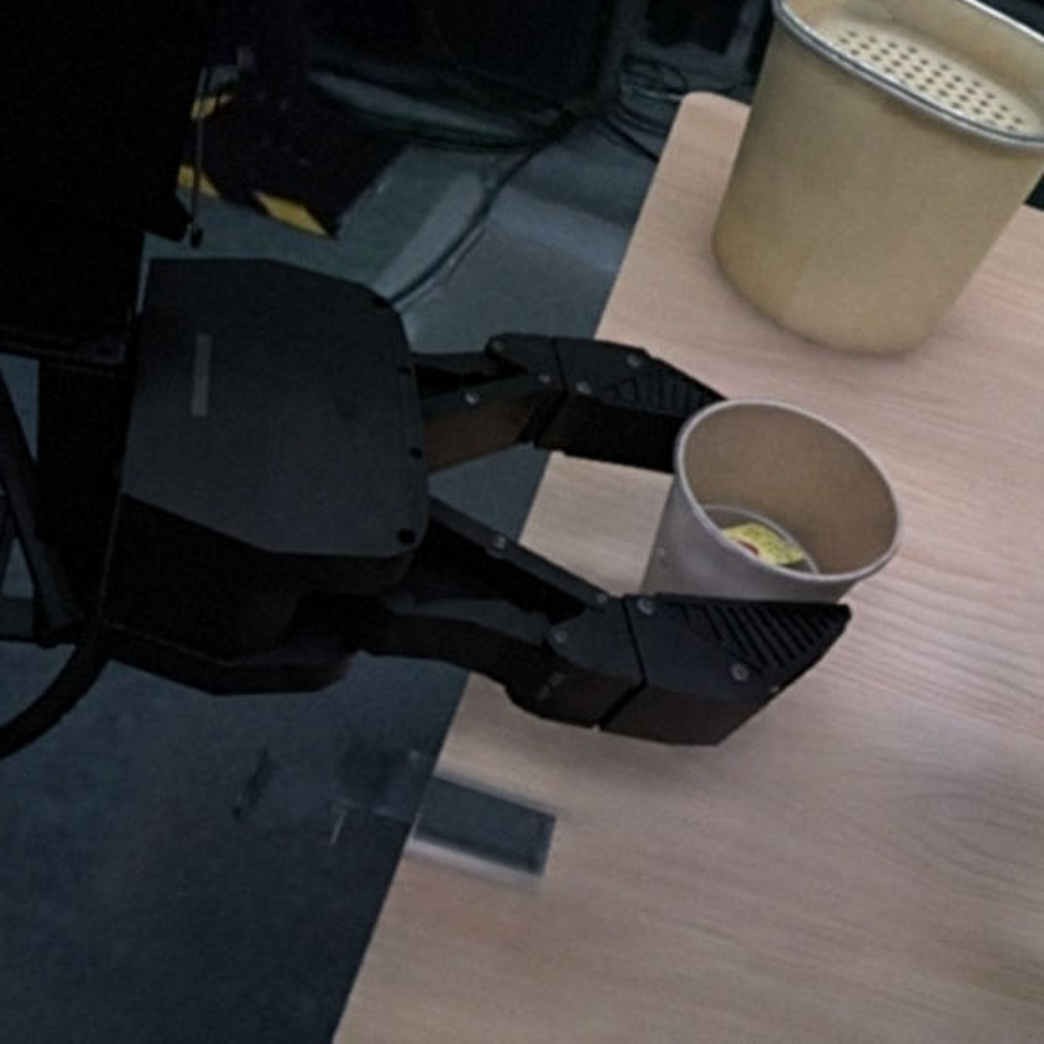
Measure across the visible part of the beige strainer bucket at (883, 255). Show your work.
Actual size ~ 12.7 cm
Opposite edges: (740, 142), (994, 244)
Size in the image = sqrt((994 - 740)**2 + (244 - 142)**2) = 274 px
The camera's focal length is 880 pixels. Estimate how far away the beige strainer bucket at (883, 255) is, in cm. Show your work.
Distance from the camera = focal length * actual size / size in the image = 880 * 12.7 / 274 = 40.8 cm
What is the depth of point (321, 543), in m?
0.158
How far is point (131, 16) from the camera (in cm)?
10.9
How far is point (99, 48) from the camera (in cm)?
11.1
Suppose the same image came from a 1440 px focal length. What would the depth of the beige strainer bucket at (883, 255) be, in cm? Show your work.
Distance from the camera = focal length * actual size / size in the image = 1440 * 12.7 / 274 = 66.7 cm
